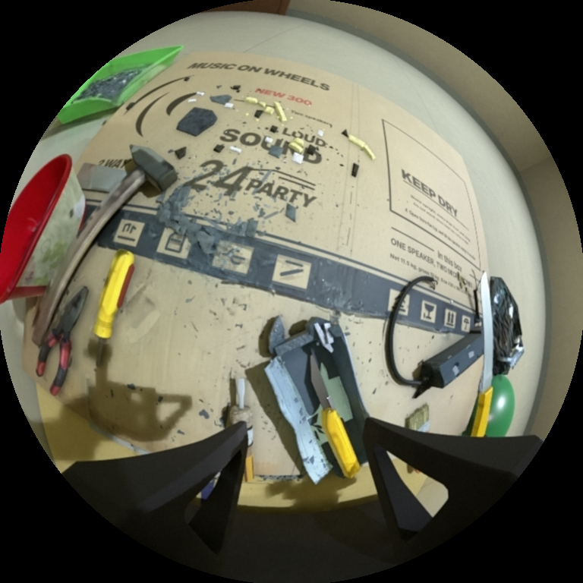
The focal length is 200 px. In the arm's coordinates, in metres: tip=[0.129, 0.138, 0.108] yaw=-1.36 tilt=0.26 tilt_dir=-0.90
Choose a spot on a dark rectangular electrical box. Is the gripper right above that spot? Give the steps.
Dark rectangular electrical box: pixel (464, 351)
Spot straight below the gripper: (268, 365)
Offset right in the image ≈ 0.361 m
Offset up in the image ≈ -0.025 m, after correcting for the viewing angle (in raw pixels, the point is above the landing spot)
Image right, in the arm's axes = (cos(yaw), sin(yaw)) = (cos(-1.36), sin(-1.36)) = (0.209, -0.978)
Image up, in the arm's axes = (-sin(yaw), cos(yaw)) = (0.978, 0.209)
Move = offset right × image right + offset up × image up = 0.361 × (0.209, -0.978) + (-0.025) × (0.978, 0.209) = (0.051, -0.358) m
Target = tip + move = (0.129, 0.138) + (0.051, -0.358) = (0.180, -0.220) m
Length of the move = √(0.051² + (-0.358)²) = 0.362 m
Lined up (within 0.02 m)? 0.362 ≥ 0.02, so no
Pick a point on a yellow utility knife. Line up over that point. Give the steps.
Yellow utility knife: pixel (334, 430)
Spot straight below the gripper: (268, 365)
Offset right in the image ≈ 0.084 m
Offset up in the image ≈ -0.100 m
Image right, in the arm's axes = (cos(yaw), sin(yaw)) = (cos(-1.36), sin(-1.36)) = (0.209, -0.978)
Image up, in the arm's axes = (-sin(yaw), cos(yaw)) = (0.978, 0.209)
Move = offset right × image right + offset up × image up = 0.084 × (0.209, -0.978) + (-0.100) × (0.978, 0.209) = (-0.080, -0.103) m
Target = tip + move = (0.129, 0.138) + (-0.080, -0.103) = (0.049, 0.035) m
Length of the move = √((-0.080)² + (-0.103)²) = 0.130 m
Lined up before the move (within 0.02 m)? 0.130 ≥ 0.02, so no
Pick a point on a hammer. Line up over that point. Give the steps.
Hammer: pixel (162, 172)
Spot straight below the gripper: (268, 365)
Offset right in the image ≈ -0.150 m
Offset up in the image ≈ 0.232 m
Image right, in the arm's axes = (cos(yaw), sin(yaw)) = (cos(-1.36), sin(-1.36)) = (0.209, -0.978)
Image up, in the arm's axes = (-sin(yaw), cos(yaw)) = (0.978, 0.209)
Move = offset right × image right + offset up × image up = -0.150 × (0.209, -0.978) + 0.232 × (0.978, 0.209) = (0.196, 0.195) m
Target = tip + move = (0.129, 0.138) + (0.196, 0.195) = (0.325, 0.333) m
Length of the move = √(0.196² + 0.195²) = 0.276 m
Lined up before the move (within 0.02 m)? 0.276 ≥ 0.02, so no
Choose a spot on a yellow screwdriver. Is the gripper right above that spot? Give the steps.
Yellow screwdriver: pixel (115, 285)
Spot straight below the gripper: (268, 365)
Offset right in the image ≈ -0.190 m
Offset up in the image ≈ 0.083 m
Image right, in the arm's axes = (cos(yaw), sin(yaw)) = (cos(-1.36), sin(-1.36)) = (0.209, -0.978)
Image up, in the arm's axes = (-sin(yaw), cos(yaw)) = (0.978, 0.209)
Move = offset right × image right + offset up × image up = -0.190 × (0.209, -0.978) + 0.083 × (0.978, 0.209) = (0.041, 0.203) m
Target = tip + move = (0.129, 0.138) + (0.041, 0.203) = (0.170, 0.341) m
Length of the move = √(0.041² + 0.203²) = 0.207 m
Lined up (within 0.02 m)? 0.207 ≥ 0.02, so no
